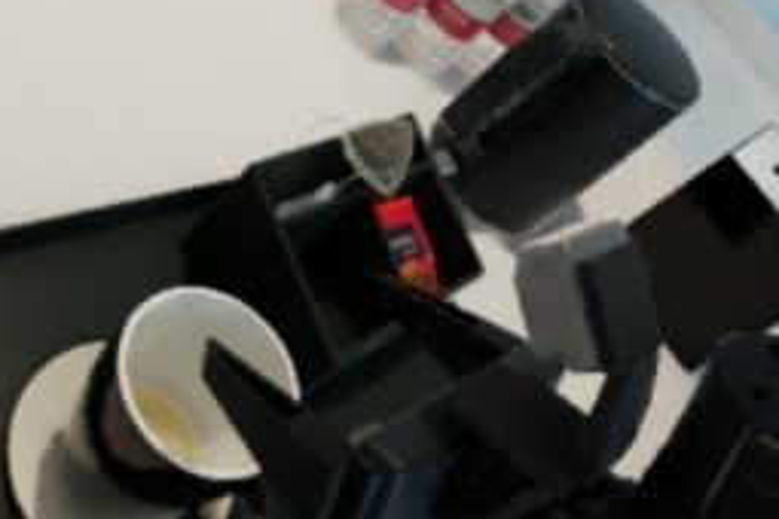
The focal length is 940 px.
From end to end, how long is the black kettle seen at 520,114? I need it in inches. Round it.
8 inches
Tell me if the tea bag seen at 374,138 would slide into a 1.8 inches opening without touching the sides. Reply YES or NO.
YES
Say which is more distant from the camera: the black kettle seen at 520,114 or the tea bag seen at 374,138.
The black kettle
